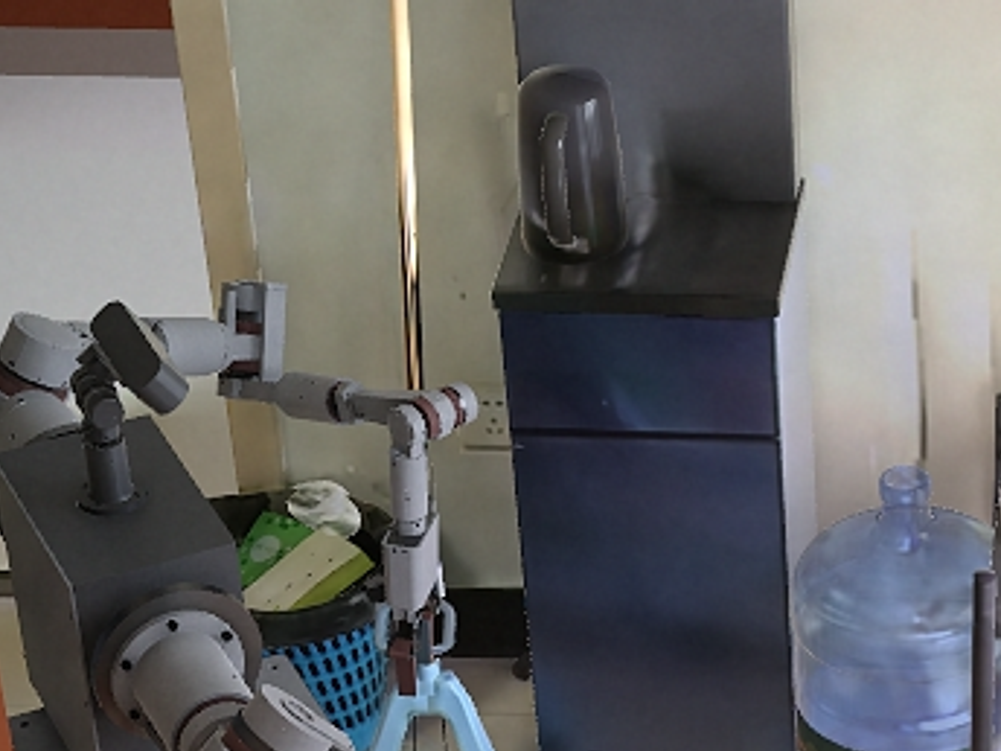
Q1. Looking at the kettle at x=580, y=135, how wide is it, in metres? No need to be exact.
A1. 0.1

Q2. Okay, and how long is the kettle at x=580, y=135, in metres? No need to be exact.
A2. 0.2

